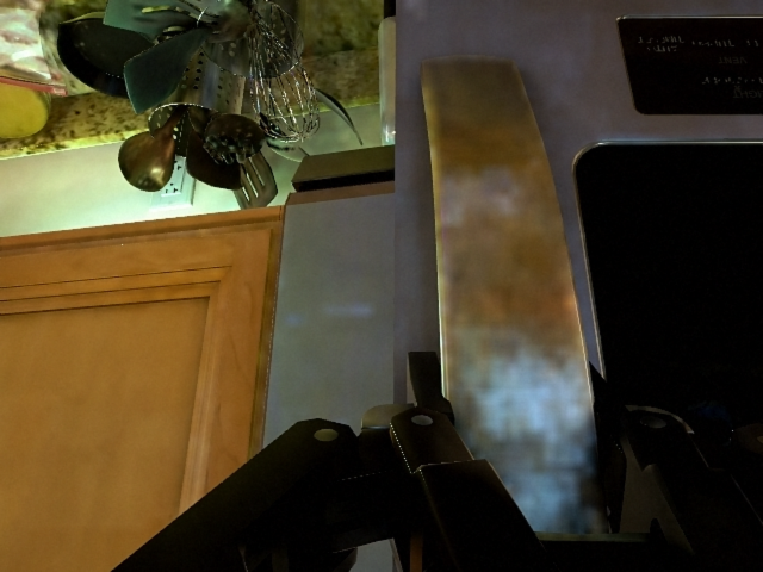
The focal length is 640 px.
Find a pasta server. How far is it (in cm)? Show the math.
Position in the image: (235, 145)
Opposite edges: (205, 135), (264, 139)
Size in pixels = √((264 − 205)² + (139 − 135)²) = 59 px
True size ≈ 7.8 cm
Depth = focal length × true size / size in pixels = 640 × 7.8 / 59 = 84.6 cm
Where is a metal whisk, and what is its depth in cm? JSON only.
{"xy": [253, 2], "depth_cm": 77.9}
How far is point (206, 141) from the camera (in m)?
0.81
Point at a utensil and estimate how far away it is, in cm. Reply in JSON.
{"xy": [122, 13], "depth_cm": 65.5}
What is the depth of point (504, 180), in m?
0.17
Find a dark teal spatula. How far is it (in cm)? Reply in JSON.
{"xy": [149, 76], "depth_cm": 71.3}
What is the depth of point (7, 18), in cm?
85.8
